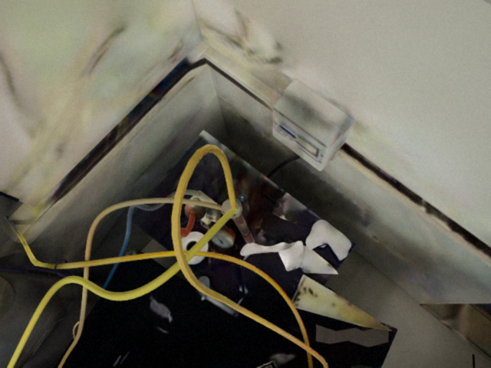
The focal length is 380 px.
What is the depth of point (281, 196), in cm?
116.7
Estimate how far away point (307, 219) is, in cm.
114.1
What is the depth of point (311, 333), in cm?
102.1
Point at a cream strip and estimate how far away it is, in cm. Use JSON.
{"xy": [330, 302], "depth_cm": 103.9}
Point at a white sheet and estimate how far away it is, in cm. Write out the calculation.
Location: (296, 256)
Opposite edges: (288, 271), (290, 243)
Apparent size = √((290 − 288)² + (271 − 243)²) = 28 px
Real size ≈ 8.2 cm
Distance from the camera = focal length × real size / apparent size = 380 × 8.2 / 28 = 111.3 cm
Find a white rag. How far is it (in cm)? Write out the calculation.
Location: (341, 250)
Opposite edges: (310, 232), (349, 248)
Apparent size = √((349 − 310)² + (248 − 232)²) = 42 px
Real size ≈ 12.0 cm
Distance from the camera = focal length × real size / apparent size = 380 × 12.0 / 42 = 108.6 cm
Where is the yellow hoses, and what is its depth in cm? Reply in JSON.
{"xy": [305, 340], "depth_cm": 81.5}
